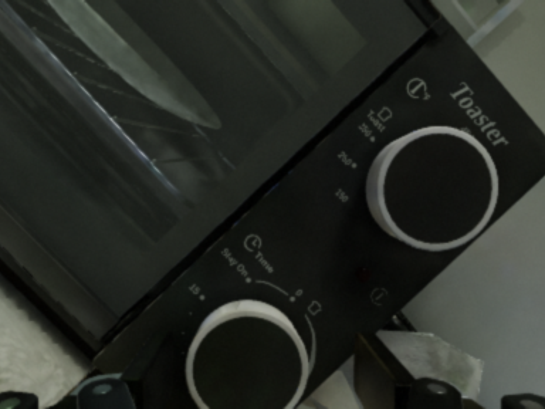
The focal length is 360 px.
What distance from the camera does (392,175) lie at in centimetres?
12.3

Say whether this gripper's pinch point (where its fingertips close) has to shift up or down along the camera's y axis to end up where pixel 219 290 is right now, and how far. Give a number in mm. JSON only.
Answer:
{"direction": "up", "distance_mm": 23}

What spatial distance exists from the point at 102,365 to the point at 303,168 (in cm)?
10.8

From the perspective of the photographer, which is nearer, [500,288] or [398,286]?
[398,286]

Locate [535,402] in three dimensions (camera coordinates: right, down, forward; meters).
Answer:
(0.059, 0.044, 0.084)

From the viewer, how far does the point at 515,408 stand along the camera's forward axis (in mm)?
82

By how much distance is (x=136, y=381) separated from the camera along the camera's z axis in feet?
0.30

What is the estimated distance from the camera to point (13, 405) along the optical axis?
0.07 m

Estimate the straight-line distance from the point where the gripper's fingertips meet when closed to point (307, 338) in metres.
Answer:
0.02

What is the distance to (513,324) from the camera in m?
1.52

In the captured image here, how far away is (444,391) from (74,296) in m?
0.13

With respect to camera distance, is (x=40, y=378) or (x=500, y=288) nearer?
(x=40, y=378)

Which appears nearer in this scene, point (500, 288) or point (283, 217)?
point (283, 217)

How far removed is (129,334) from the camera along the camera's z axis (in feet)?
0.44

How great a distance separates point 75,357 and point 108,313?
1.28 inches

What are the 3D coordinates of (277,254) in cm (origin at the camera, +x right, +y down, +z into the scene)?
(0.2, 1.9, 13.8)

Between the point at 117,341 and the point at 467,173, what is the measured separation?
140mm

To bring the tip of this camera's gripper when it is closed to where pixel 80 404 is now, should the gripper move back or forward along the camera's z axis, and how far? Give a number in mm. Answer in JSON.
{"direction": "back", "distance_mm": 60}

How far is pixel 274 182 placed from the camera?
144 mm

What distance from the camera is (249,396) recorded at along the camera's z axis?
12.2cm

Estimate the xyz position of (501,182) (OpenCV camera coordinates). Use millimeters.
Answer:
(89, -8, 145)

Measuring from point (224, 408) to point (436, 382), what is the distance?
0.07 m

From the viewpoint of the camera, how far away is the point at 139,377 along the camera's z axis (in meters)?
0.09

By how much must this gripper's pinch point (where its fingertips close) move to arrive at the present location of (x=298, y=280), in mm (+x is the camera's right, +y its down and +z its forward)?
(14, -27, 2)

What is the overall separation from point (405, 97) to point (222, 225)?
0.09 meters
